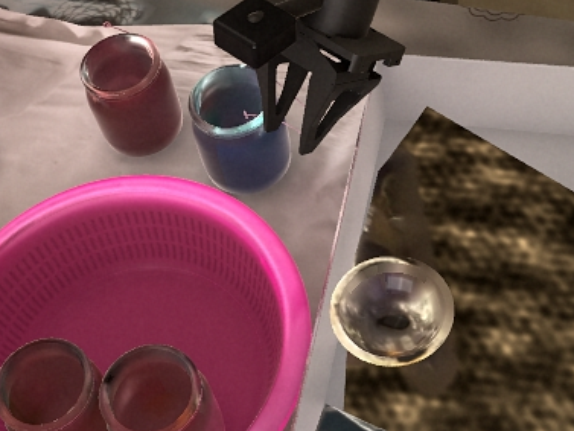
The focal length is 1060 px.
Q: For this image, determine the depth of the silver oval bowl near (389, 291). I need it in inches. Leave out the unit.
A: 31.1
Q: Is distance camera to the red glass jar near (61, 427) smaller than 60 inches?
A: yes
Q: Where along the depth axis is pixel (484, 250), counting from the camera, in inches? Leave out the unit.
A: 32.6
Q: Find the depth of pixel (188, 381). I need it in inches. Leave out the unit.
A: 33.2
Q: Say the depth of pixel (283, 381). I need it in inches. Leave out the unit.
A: 30.6
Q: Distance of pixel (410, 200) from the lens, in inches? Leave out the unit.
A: 34.0
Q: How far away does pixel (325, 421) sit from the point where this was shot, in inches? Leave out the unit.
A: 29.5
